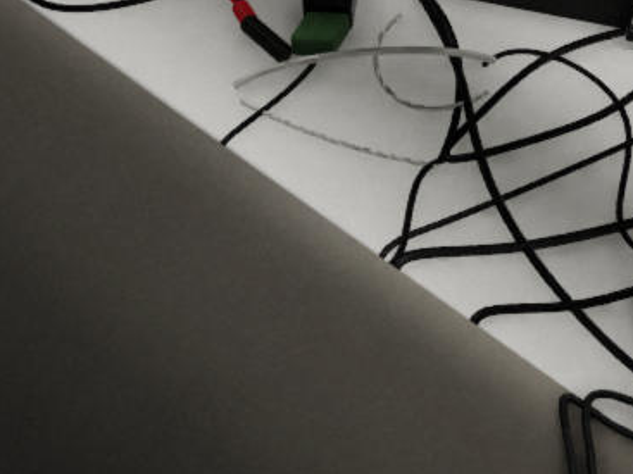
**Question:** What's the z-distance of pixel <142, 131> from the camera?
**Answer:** ~62.3 cm

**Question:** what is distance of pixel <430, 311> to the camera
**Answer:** ~54.8 cm

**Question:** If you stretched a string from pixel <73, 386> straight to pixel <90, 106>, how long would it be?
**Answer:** ~17.3 cm

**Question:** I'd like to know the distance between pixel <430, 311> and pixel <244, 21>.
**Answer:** ~22.0 cm

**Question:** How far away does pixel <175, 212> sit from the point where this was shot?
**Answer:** ~59.0 cm

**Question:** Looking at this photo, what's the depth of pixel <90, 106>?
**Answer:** ~63.5 cm

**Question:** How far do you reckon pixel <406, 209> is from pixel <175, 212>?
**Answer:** ~12.0 cm

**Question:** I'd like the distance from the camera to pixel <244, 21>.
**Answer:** ~66.0 cm

